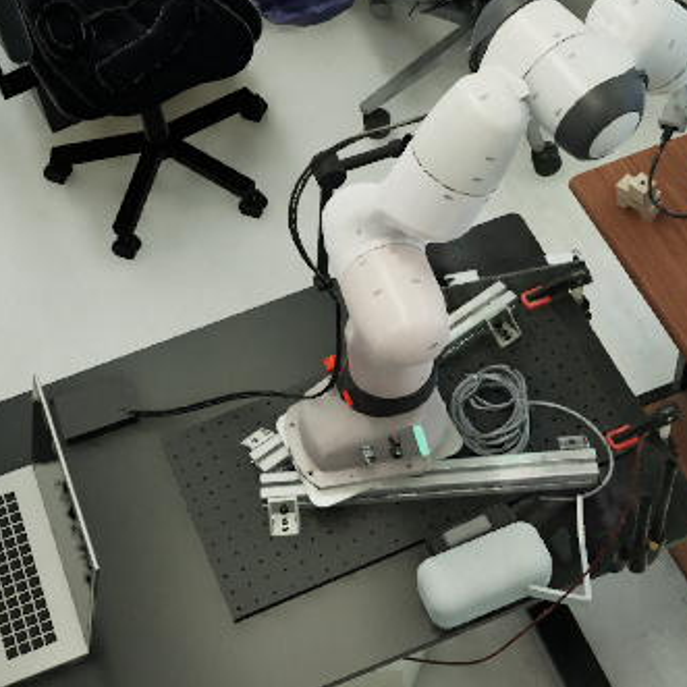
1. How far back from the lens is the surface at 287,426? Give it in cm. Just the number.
205
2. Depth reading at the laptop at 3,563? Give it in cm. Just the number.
203
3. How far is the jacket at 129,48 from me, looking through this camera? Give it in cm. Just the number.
281
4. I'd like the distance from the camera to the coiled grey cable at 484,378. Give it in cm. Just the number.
210
